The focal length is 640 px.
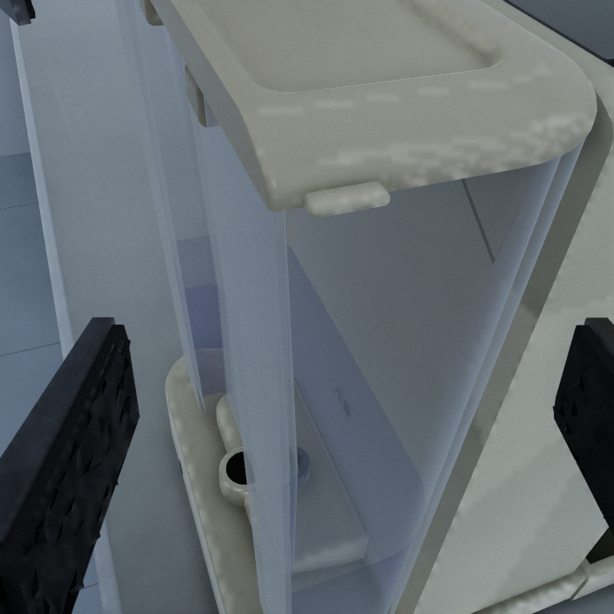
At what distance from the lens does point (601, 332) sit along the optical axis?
112mm

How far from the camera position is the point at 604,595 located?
334 millimetres

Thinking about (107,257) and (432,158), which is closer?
(432,158)

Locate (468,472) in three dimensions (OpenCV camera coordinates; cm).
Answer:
(4.9, 5.0, 19.3)

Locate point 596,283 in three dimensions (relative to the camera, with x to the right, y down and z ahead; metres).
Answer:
(0.066, -0.005, 0.145)

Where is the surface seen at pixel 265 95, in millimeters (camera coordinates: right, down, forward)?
(-6, -31, 93)

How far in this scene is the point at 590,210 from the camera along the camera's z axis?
0.126 meters

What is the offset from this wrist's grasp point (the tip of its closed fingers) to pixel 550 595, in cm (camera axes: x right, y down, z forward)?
(11.1, 12.8, 18.9)

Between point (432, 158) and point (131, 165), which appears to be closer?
point (432, 158)

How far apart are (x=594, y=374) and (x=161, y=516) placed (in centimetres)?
29.7

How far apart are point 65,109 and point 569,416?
689 millimetres

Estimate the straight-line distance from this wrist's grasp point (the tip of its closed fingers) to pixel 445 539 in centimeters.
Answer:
12.6

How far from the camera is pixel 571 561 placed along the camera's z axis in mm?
299

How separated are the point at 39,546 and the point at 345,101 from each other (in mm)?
73

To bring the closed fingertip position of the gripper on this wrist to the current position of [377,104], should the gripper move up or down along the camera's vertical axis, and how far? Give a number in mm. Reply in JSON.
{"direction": "up", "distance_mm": 42}

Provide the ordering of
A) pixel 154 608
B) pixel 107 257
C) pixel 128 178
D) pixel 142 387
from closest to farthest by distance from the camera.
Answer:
pixel 154 608, pixel 142 387, pixel 107 257, pixel 128 178

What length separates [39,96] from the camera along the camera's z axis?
0.707 meters

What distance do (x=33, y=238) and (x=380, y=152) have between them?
6.278 feet

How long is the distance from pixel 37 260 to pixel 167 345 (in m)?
1.468

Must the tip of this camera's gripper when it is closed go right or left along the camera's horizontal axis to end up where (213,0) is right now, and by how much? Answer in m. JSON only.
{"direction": "left", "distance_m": 0.027}

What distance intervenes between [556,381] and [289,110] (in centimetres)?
11.6

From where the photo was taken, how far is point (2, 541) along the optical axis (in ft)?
0.244

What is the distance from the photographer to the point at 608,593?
0.335 meters

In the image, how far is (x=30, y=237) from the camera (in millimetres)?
1827

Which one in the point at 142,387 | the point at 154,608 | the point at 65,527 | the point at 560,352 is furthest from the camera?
the point at 142,387

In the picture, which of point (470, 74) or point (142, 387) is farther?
point (142, 387)

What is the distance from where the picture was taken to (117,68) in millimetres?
769
